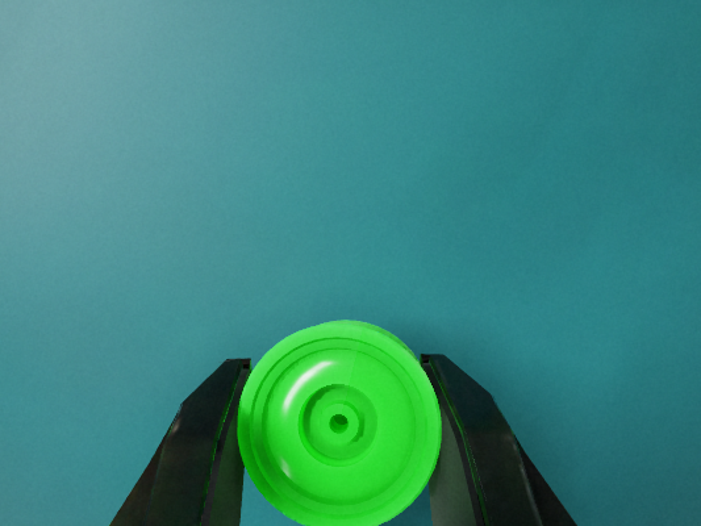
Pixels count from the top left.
(1) Under 41 mm from the camera, the green plastic hub near (x=326, y=464)? True or false?
Solution: False.
(2) Estimate the true distance between point (x=443, y=391) and the green plastic hub near (x=326, y=464).
Solution: Approximately 23 mm.
(3) What distance is point (x=284, y=463) from the camera at?
Solution: Approximately 97 mm.
(4) Find the distance between point (x=222, y=518) and the camera.
Solution: Approximately 84 mm.
(5) Taking depth into account, what's the distance between point (x=425, y=359) and point (x=475, y=442)?
Solution: Approximately 30 mm.
